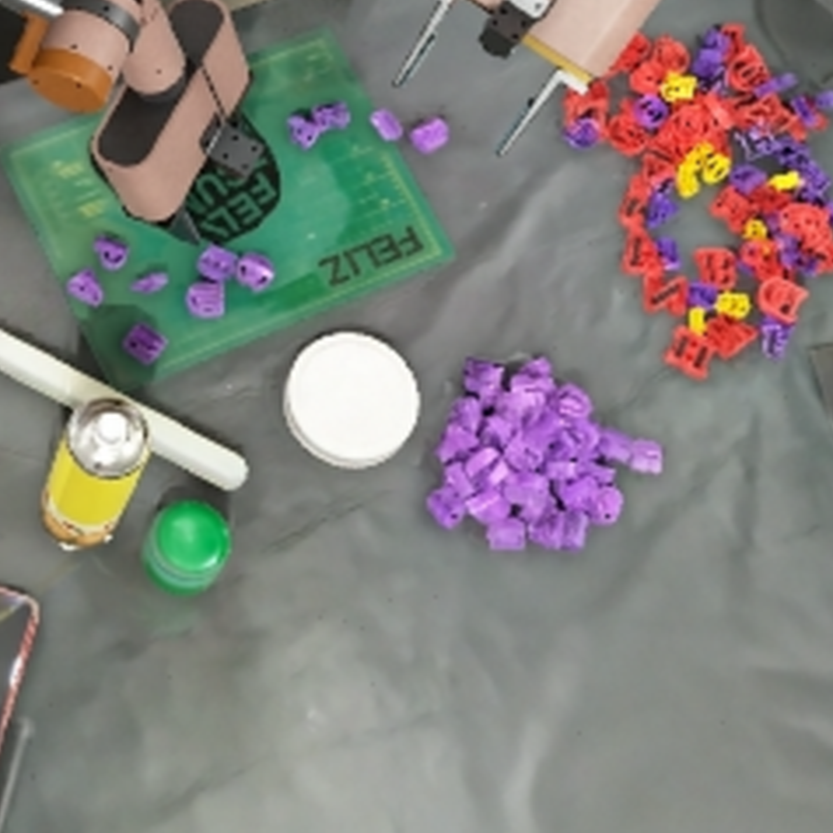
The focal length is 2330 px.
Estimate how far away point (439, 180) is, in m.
1.871
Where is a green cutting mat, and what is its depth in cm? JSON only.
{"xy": [309, 229], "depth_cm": 183.2}
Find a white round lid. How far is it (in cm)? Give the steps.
Location: (341, 404)
Opposite edges: (290, 370), (410, 430)
Span in pixels = √((410 − 290)² + (430 − 370)²) = 134 px
Actual span ≈ 10.0 cm
Distance = focal length × actual span / span in pixels = 2330 × 10.0 / 134 = 173.9 cm
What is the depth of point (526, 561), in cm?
173.4
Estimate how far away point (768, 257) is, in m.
1.880
